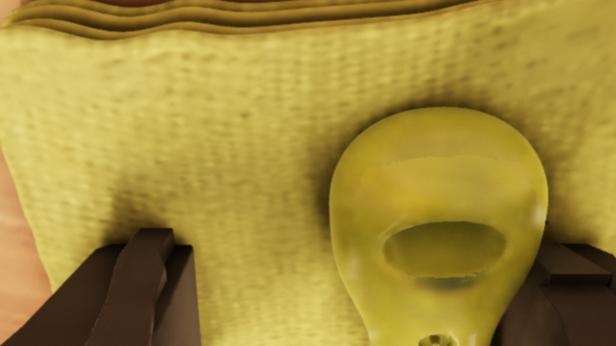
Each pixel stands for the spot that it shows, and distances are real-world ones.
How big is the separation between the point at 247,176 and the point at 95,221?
0.020 metres

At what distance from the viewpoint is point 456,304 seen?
0.250ft

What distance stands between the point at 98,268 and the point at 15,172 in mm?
14

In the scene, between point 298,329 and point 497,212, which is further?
point 298,329

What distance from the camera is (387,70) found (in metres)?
0.072

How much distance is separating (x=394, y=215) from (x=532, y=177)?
0.046ft

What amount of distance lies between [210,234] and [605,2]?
4.9 centimetres

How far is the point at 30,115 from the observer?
7.5 centimetres

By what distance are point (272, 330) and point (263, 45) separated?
0.042 meters

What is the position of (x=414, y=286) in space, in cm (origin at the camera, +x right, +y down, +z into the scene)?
(1.1, 1.2, 7.4)

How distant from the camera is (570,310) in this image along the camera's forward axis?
0.069 metres

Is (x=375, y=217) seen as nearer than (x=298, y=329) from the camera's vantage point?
Yes

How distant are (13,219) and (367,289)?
0.052 meters

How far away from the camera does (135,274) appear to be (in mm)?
77

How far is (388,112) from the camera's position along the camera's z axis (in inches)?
2.94

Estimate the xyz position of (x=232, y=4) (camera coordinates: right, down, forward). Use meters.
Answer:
(-0.008, -0.019, 0.078)

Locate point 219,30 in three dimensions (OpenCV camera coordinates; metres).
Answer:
(-0.009, -0.014, 0.073)

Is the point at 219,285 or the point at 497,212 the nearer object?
the point at 497,212

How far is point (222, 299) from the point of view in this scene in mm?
92

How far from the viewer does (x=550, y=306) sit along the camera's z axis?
7.1cm

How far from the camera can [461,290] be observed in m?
0.074
